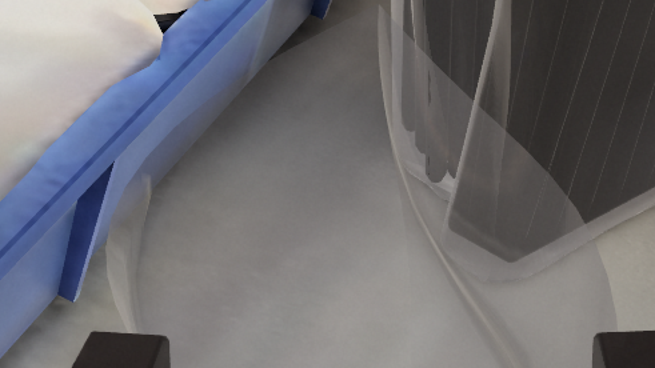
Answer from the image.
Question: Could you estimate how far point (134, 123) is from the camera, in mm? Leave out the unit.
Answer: 416

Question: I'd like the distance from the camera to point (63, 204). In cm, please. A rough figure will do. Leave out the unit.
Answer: 39

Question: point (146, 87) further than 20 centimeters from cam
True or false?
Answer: true

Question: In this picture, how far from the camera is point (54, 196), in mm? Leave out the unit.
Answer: 389

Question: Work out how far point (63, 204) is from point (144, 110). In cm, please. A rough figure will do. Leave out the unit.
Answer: 4

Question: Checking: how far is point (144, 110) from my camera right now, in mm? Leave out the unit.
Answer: 419

